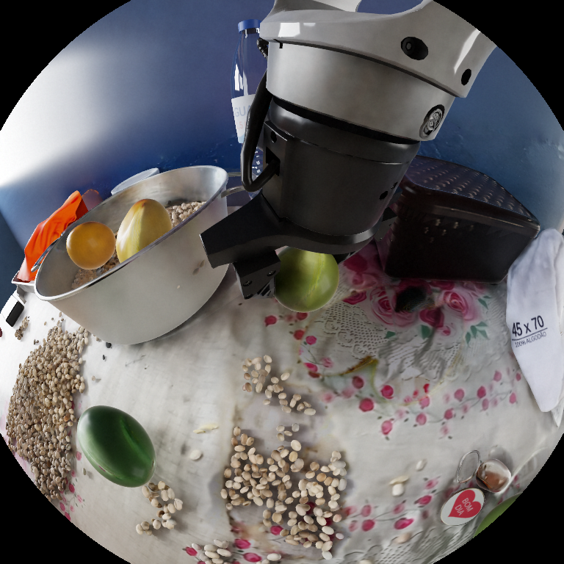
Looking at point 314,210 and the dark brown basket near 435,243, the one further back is the dark brown basket near 435,243.
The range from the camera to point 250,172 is 8.4 cm.
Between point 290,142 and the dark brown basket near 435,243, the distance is 20.9 cm.
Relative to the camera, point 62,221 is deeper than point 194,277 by 13.8 cm.
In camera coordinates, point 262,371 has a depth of 18.1 cm.
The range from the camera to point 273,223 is 11.0 cm.
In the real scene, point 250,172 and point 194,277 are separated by 14.2 cm, point to point.
